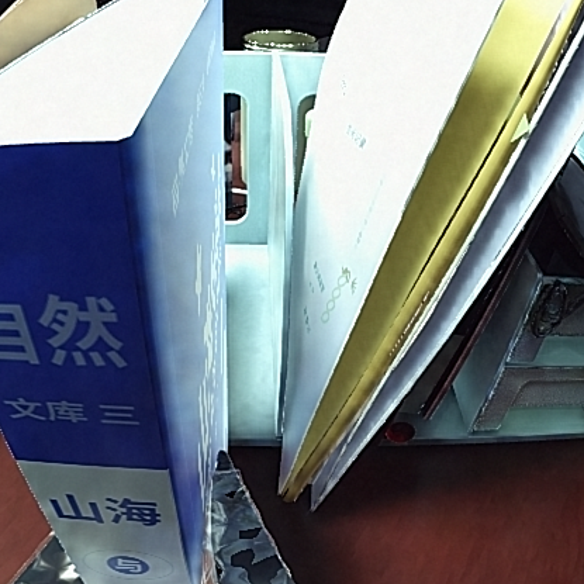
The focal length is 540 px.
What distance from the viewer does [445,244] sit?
166 mm

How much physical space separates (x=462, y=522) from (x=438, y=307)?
15.4 centimetres

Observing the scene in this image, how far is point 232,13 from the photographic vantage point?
47.3 centimetres

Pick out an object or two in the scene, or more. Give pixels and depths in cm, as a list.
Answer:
- blue book (83, 367): 3.7 cm
- dark pouch (570, 235): 21.5 cm
- white paper document (365, 114): 18.1 cm

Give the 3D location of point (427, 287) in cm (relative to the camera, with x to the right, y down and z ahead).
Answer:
(4.5, -0.2, 17.7)

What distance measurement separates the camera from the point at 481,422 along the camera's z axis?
31.0 cm

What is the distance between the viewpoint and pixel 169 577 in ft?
0.194

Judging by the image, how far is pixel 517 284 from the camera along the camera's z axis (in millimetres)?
261

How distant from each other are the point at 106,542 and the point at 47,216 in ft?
0.133

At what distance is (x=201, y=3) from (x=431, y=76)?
0.085m

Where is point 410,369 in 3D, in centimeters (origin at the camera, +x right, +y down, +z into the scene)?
(4.6, 2.9, 20.4)

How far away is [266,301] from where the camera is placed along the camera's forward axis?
0.400 m

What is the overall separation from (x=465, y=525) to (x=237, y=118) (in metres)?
0.603

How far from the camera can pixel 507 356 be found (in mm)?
273

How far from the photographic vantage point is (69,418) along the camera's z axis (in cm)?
4.0
